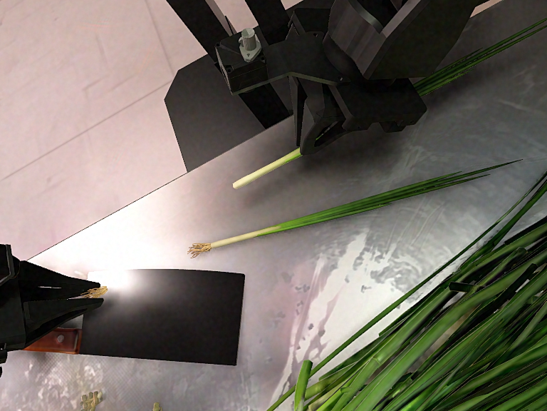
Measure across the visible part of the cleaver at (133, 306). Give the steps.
Actual span: about 8.9 cm
Edges: (129, 358), (136, 269)
Apparent span = sqrt((136 - 129)^2 + (358 - 269)^2) = 89 px
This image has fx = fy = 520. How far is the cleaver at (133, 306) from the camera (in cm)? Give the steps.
Depth = focal length * actual span / apparent span = 520 * 8.9 / 89 = 52.0 cm
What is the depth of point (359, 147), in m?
0.502
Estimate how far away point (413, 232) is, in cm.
46.0
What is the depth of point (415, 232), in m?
0.460
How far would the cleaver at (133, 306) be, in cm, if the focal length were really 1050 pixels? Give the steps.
Depth = focal length * actual span / apparent span = 1050 * 8.9 / 89 = 105.0 cm
